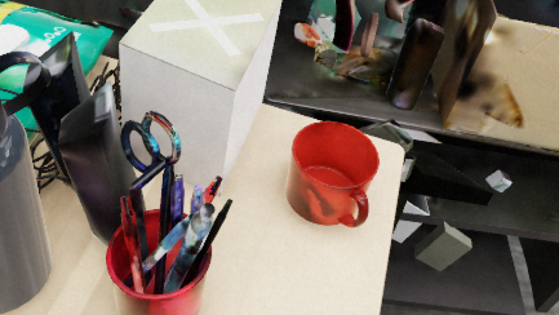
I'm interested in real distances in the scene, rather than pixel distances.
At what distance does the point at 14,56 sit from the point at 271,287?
30.9cm

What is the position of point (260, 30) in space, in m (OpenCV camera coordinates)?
(-0.019, -0.126, 0.596)

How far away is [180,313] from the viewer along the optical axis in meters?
0.510

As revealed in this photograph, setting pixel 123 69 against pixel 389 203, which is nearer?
pixel 123 69

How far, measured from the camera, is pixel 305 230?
0.635 m

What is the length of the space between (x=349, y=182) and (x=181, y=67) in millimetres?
240

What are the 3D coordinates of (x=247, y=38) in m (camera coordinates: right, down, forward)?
(-0.031, -0.116, 0.585)

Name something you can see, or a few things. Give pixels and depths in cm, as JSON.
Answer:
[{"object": "marker pen", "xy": [180, 264], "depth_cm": 50.3}, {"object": "red mug", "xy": [325, 155], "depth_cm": 67.5}, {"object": "red pen cup", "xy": [158, 309], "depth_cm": 49.1}]

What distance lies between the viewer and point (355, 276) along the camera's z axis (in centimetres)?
60.6

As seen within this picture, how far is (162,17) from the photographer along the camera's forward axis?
0.585 meters

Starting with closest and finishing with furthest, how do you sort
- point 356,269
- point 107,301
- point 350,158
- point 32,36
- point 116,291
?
point 116,291 < point 107,301 < point 356,269 < point 350,158 < point 32,36

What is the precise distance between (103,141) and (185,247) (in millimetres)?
103

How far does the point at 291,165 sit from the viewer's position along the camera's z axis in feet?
2.017

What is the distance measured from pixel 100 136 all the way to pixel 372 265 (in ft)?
1.004

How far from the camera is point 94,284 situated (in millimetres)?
560

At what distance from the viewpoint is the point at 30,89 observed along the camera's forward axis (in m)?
0.443

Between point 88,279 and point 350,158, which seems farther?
point 350,158

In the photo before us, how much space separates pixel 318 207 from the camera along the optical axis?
612 mm
